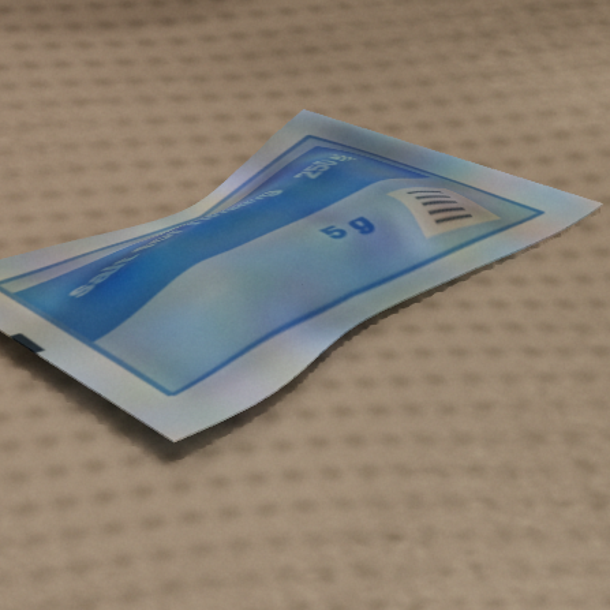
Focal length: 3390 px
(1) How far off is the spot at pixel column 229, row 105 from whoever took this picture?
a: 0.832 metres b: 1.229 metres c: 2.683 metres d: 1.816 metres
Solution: a
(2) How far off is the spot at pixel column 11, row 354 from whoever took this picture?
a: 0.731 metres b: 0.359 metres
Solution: a
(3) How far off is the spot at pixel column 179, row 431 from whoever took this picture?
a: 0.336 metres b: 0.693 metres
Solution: b
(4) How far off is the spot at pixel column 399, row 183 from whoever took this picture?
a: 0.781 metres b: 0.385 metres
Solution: a
